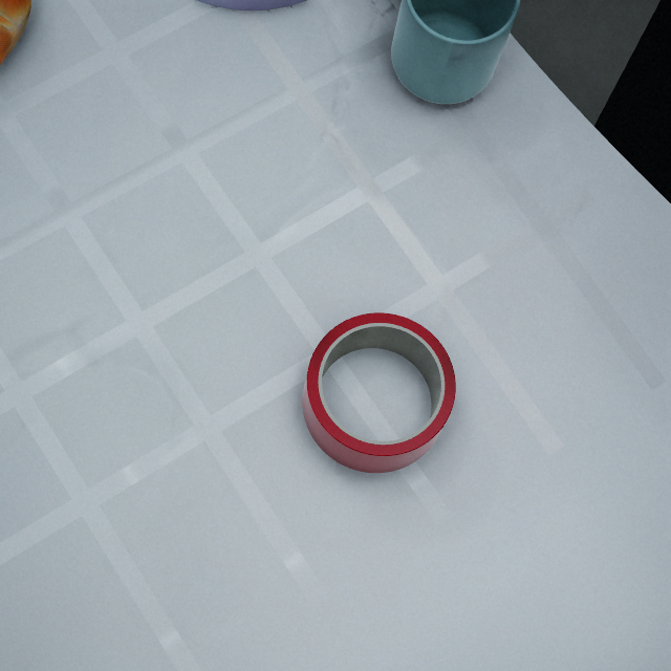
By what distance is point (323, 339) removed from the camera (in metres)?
1.083

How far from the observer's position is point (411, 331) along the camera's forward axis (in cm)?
108.9

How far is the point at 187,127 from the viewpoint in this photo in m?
1.172

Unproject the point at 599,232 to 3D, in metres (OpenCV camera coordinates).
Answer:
(0.183, -0.072, 1.173)

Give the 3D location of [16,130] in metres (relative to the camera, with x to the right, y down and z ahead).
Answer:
(-0.219, -0.140, 1.160)

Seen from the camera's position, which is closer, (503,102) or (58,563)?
(58,563)

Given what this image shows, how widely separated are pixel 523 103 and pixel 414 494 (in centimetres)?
29.7

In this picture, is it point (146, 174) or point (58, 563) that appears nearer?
point (58, 563)

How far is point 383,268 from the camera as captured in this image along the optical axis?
1151mm

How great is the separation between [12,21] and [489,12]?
1.076ft

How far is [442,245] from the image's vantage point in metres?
1.160

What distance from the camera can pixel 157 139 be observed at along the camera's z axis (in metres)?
1.167

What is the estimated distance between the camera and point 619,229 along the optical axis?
1.175 m

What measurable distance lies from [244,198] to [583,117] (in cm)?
24.9

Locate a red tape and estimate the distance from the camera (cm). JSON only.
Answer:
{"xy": [428, 358], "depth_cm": 109.6}

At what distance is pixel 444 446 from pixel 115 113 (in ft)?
1.059

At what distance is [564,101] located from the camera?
1203 millimetres
